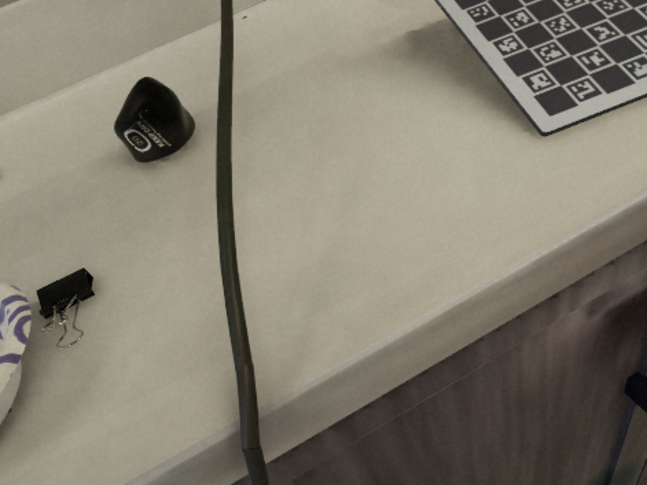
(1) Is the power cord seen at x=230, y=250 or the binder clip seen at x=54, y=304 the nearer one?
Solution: power cord
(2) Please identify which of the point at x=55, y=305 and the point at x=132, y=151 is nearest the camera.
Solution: point at x=55, y=305
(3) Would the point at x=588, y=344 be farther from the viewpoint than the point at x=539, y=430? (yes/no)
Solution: no
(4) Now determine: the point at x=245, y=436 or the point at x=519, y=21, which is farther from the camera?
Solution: point at x=519, y=21
